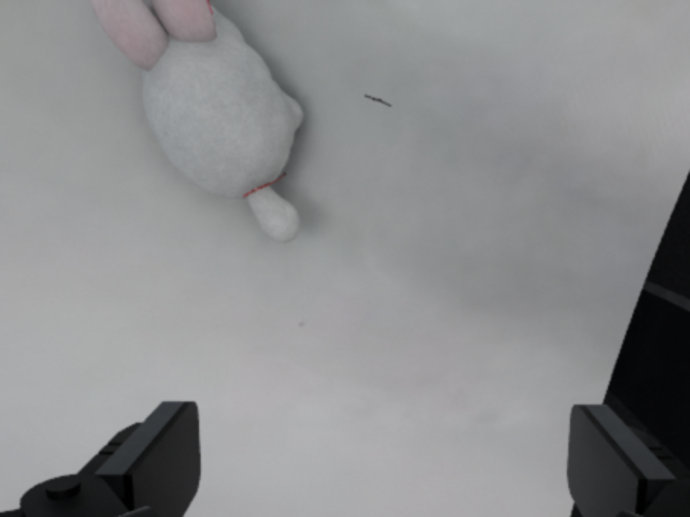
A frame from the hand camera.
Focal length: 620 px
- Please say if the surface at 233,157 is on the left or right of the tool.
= left
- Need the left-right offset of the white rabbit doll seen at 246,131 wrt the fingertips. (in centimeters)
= 7.6 left
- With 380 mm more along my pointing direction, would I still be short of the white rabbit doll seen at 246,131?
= no
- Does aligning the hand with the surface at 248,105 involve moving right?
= no
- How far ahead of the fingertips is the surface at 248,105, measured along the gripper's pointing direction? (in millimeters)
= 213
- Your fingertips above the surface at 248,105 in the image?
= no
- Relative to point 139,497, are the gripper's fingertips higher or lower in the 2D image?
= higher
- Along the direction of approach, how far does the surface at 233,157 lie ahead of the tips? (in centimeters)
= 21.2
